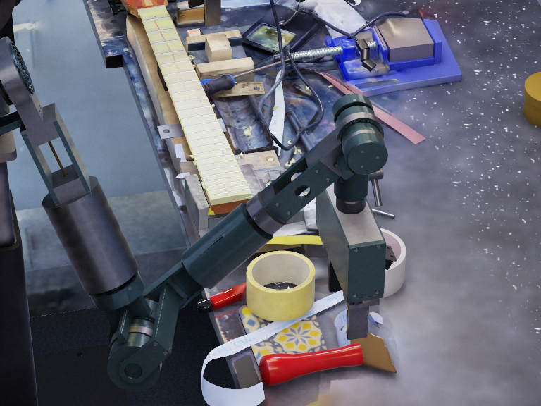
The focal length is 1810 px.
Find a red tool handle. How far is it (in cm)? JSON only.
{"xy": [274, 367], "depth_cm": 224.2}
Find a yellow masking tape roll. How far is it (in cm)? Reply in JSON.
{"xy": [284, 269], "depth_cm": 240.2}
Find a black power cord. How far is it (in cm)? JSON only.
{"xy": [282, 63], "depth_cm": 268.3}
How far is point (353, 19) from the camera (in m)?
2.87
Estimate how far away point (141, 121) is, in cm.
355.6
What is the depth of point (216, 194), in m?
2.40
